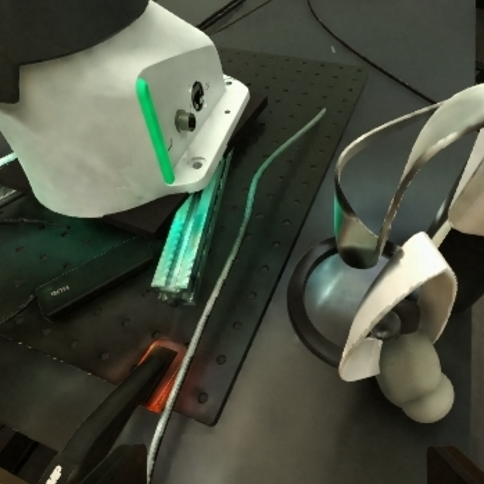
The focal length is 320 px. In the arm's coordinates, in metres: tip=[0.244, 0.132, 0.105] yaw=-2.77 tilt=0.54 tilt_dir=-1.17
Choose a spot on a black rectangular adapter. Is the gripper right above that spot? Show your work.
Black rectangular adapter: pixel (70, 284)
Going straight down, the gripper lands at: (287, 469)
Gap right in the image ≈ -0.157 m
Gap up in the image ≈ 0.112 m
Image right, in the arm's axes = (cos(yaw), sin(yaw)) = (cos(-2.77), sin(-2.77)) = (-0.932, -0.363)
Image up, in the arm's axes = (-sin(yaw), cos(yaw)) = (0.363, -0.932)
Move = gap right × image right + gap up × image up = -0.157 × (-0.932, -0.363) + 0.112 × (0.363, -0.932) = (0.187, -0.047) m
Goal = tip + move = (0.244, 0.132) + (0.187, -0.047) = (0.431, 0.085) m
Distance to move = √(0.187² + (-0.047)²) = 0.193 m
Lined up (within 0.02 m)? 0.193 ≥ 0.02, so no
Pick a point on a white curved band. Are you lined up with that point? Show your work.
White curved band: pixel (404, 321)
Going straight down, the gripper lands at: (287, 469)
Gap right in the image ≈ 0.060 m
Gap up in the image ≈ 0.063 m
Image right, in the arm's axes = (cos(yaw), sin(yaw)) = (cos(-2.77), sin(-2.77)) = (-0.932, -0.363)
Image up, in the arm's axes = (-sin(yaw), cos(yaw)) = (0.363, -0.932)
Move = gap right × image right + gap up × image up = 0.060 × (-0.932, -0.363) + 0.063 × (0.363, -0.932) = (-0.033, -0.080) m
Goal = tip + move = (0.244, 0.132) + (-0.033, -0.080) = (0.211, 0.052) m
Distance to move = √((-0.033)² + (-0.080)²) = 0.087 m
Lined up (within 0.02 m)? 0.087 ≥ 0.02, so no
